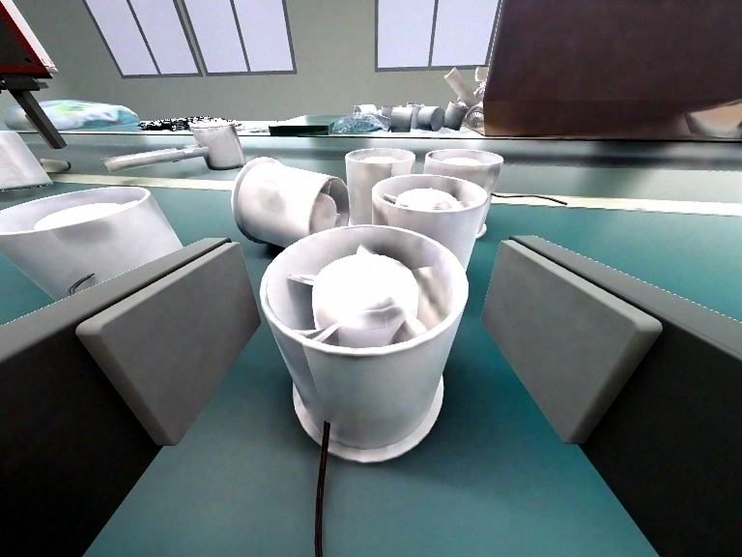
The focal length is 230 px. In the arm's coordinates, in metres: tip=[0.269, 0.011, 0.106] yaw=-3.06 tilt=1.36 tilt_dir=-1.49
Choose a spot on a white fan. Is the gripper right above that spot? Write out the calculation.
White fan: pixel (225, 157)
Spot straight below the gripper: (370, 325)
Gap right in the picture ≈ -0.214 m
Gap up in the picture ≈ 0.325 m
Picture right, in the arm's axes = (cos(yaw), sin(yaw)) = (cos(-3.06), sin(-3.06)) = (-0.997, -0.082)
Picture up, in the arm's axes = (-sin(yaw), cos(yaw)) = (0.082, -0.997)
Move = gap right · picture right + gap up · picture up = -0.214 · (-0.997, -0.082) + 0.325 · (0.082, -0.997) = (0.240, -0.306) m
Target = tip + move = (0.269, 0.011) + (0.240, -0.306) = (0.509, -0.295) m
Length of the move = √(0.240² + (-0.306)²) = 0.389 m
Lined up (within 0.02 m)? 0.389 ≥ 0.02, so no
